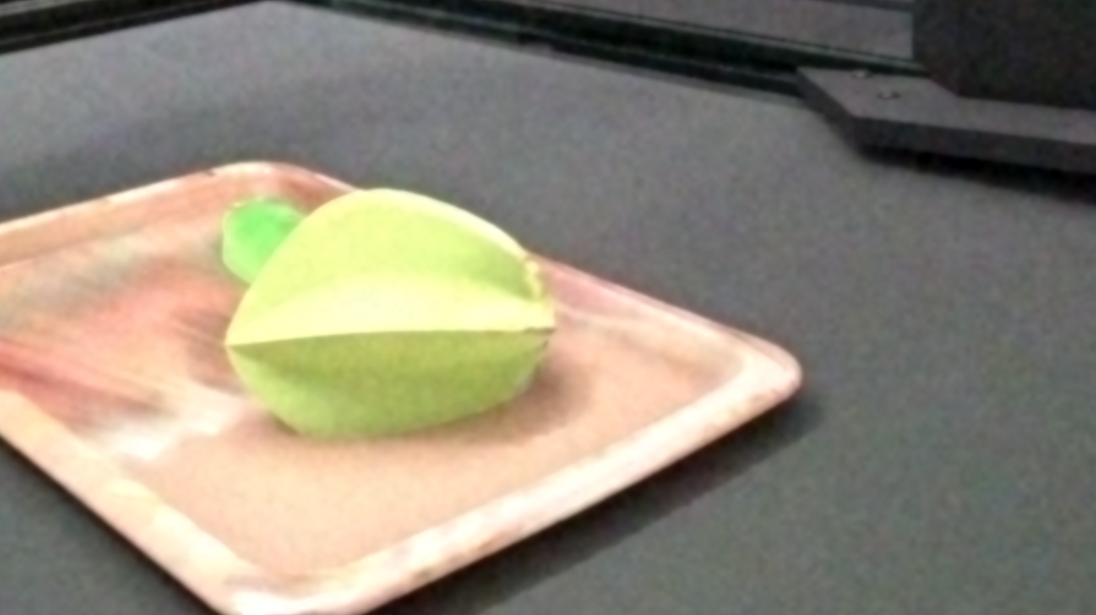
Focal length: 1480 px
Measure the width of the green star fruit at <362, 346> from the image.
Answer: 2.8 in.
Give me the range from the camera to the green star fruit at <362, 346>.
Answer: 12.1 in.
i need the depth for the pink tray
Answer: 13.7 in.
